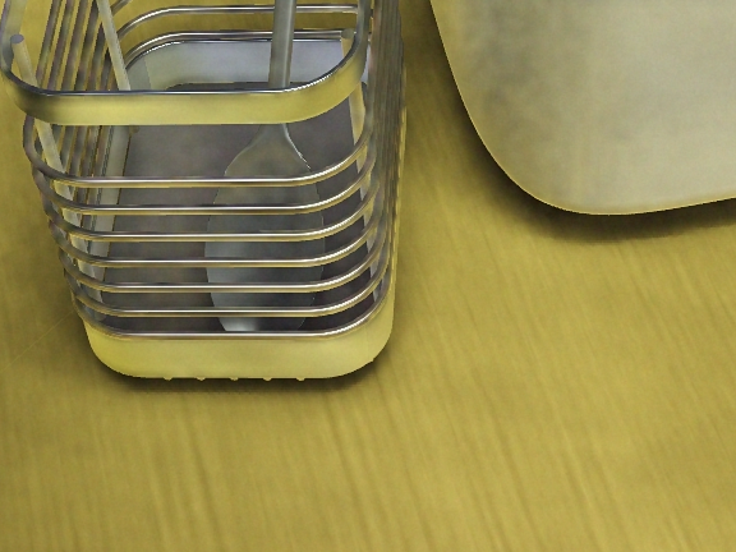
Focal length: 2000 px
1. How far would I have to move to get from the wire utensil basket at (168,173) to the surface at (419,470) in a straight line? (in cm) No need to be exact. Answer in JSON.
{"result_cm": 11}
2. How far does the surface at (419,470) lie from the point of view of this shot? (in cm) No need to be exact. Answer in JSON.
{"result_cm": 45}
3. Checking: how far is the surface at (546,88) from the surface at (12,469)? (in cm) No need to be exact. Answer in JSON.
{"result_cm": 15}
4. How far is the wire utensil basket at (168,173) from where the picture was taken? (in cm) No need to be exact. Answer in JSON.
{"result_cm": 51}
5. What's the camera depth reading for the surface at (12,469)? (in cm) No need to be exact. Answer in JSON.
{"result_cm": 46}
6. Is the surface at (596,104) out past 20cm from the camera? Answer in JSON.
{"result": true}
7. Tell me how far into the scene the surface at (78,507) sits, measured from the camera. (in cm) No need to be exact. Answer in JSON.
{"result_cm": 46}
